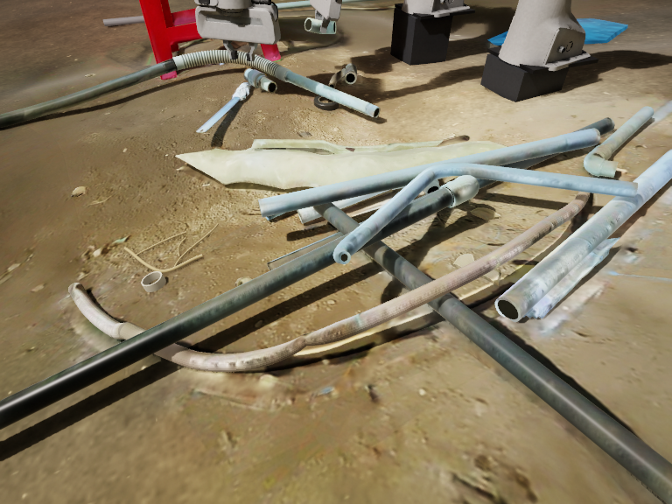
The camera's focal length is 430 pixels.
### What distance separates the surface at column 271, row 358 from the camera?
Approximately 0.509 meters.

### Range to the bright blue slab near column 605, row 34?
1.631 meters from the camera.

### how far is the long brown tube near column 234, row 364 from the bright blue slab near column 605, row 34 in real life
I'd say 1.862 meters.

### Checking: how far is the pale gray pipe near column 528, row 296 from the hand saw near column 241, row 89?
Roughly 0.911 meters in a straight line.

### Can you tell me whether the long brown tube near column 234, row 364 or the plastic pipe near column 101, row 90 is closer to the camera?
Closer: the long brown tube

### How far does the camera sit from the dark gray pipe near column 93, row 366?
Estimated at 0.501 meters.

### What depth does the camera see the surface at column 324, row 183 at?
Approximately 0.864 meters.

